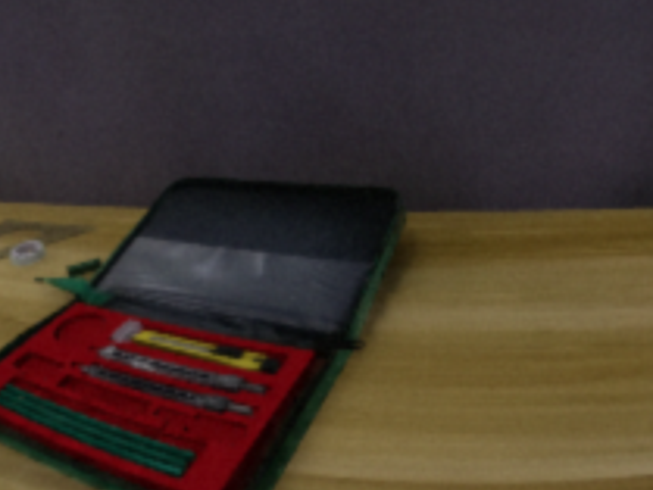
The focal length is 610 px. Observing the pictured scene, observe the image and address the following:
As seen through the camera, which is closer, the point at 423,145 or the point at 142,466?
the point at 142,466

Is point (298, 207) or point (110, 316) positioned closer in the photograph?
point (110, 316)

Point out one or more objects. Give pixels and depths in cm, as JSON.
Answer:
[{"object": "yellow utility knife", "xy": [242, 360], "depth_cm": 43.6}]

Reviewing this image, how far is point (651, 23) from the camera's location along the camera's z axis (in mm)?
496

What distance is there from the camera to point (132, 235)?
617 mm

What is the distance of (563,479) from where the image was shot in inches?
12.34

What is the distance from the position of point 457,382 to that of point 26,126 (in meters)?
0.637

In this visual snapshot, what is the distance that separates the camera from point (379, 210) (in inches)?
22.62

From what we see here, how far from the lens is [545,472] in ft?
1.053

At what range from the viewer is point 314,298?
0.498 m

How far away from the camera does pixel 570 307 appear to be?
18.25 inches

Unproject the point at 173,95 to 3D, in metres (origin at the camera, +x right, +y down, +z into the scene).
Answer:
(-0.176, -0.160, 0.661)

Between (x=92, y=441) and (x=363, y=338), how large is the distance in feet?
0.709

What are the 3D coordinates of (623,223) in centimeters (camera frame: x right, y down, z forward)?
(30.3, -1.7, 57.8)

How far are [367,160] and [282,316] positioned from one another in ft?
0.757

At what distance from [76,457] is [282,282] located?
8.99 inches

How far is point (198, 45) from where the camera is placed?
621 mm

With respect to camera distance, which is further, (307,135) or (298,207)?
(307,135)
